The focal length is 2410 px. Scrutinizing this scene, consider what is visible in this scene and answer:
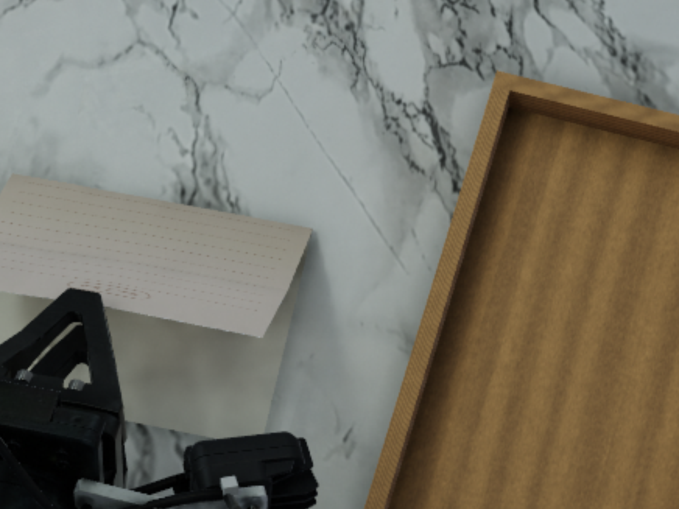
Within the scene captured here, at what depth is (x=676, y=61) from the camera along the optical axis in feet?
3.623

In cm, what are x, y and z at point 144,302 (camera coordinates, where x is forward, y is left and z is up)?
(100.1, 8.1, -2.0)

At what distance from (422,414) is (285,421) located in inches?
2.36

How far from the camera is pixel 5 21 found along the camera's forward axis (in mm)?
1125

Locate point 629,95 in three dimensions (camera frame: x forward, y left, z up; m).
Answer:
(1.099, -0.132, 0.072)

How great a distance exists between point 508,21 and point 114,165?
0.194 metres

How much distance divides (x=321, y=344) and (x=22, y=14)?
0.715 feet

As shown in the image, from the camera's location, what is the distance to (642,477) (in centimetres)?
102.2

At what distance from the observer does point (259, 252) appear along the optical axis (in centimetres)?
105.6

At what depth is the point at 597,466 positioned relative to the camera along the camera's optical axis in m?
1.024

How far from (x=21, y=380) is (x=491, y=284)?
9.09 inches

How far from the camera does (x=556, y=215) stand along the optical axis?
106.9 centimetres

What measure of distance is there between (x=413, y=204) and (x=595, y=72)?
0.346 feet

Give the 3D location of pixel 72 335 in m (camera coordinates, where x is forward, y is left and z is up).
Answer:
(1.005, 0.112, -0.034)

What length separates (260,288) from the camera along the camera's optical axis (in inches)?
40.57

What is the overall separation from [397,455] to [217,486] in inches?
4.61

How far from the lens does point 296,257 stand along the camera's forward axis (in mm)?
1055

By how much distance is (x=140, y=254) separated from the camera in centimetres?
104.6
